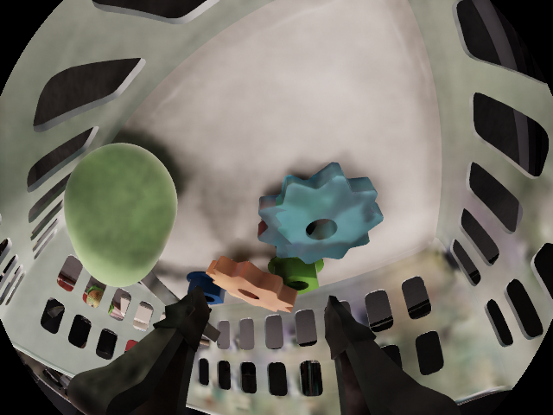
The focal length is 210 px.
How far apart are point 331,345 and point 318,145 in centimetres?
8.4

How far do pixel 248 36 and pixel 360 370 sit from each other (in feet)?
0.347

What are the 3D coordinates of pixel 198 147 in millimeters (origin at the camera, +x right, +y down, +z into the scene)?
(-27, -21, 65)

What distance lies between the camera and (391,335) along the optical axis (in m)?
0.091

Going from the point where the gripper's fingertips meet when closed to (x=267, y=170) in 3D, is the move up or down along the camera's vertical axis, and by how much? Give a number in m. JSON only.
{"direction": "up", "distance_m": 0.059}

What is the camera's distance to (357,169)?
0.071 metres

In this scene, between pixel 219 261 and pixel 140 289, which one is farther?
pixel 140 289

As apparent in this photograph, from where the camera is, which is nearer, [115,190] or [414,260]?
[115,190]

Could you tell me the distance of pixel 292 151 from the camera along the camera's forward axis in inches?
2.64

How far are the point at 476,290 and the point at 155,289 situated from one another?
19.0cm

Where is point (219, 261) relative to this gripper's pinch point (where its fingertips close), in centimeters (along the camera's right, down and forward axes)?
(-2.3, -2.0, 0.4)

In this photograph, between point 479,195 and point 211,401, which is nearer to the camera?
point 479,195

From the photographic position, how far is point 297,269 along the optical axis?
10.2 centimetres

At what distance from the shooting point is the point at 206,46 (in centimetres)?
4.1

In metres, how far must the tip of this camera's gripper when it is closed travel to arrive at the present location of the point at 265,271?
0.031

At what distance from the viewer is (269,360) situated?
11.9 centimetres

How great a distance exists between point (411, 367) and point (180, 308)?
12.7 cm

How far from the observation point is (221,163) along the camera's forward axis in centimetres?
7.0

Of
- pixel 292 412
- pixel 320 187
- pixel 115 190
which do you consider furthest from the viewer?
pixel 292 412

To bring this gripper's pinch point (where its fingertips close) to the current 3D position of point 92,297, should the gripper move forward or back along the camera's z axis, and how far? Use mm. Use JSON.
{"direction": "forward", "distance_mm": 81}

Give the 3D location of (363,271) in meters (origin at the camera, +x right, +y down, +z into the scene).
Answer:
(0.056, 0.041, 0.121)

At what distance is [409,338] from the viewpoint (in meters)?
0.084

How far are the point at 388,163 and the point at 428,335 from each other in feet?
0.984

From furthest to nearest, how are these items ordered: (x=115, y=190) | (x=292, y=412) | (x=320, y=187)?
(x=292, y=412)
(x=320, y=187)
(x=115, y=190)

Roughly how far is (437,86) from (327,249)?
0.080 meters

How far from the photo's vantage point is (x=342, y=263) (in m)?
0.117

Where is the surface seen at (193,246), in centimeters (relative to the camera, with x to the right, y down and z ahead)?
(-4.6, 2.2, 10.6)
